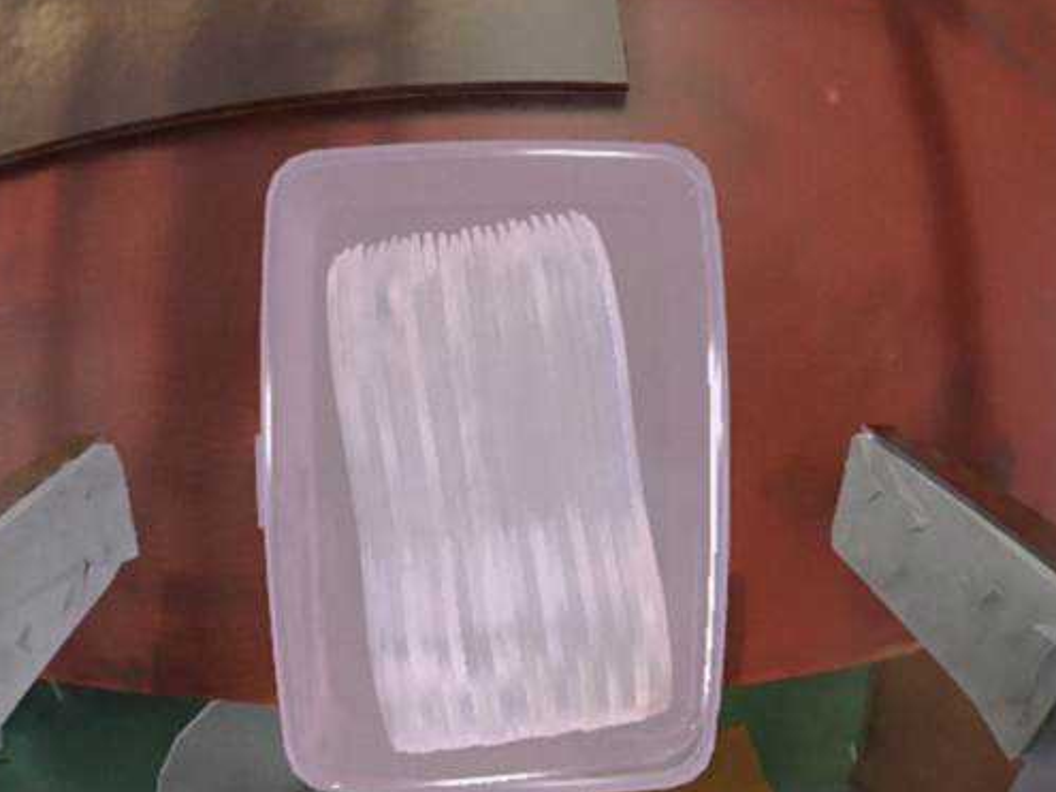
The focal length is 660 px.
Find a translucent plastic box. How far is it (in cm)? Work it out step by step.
Position in the image: (434, 291)
Endpoints: (256, 469), (729, 469)
Size in pixels = 729 - 256 = 473 px
Real size ≈ 5.8 cm
Distance from the camera = focal length * real size / size in pixels = 660 * 5.8 / 473 = 8.1 cm
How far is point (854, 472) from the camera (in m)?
0.067
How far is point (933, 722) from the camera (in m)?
0.772
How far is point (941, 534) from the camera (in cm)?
5.0
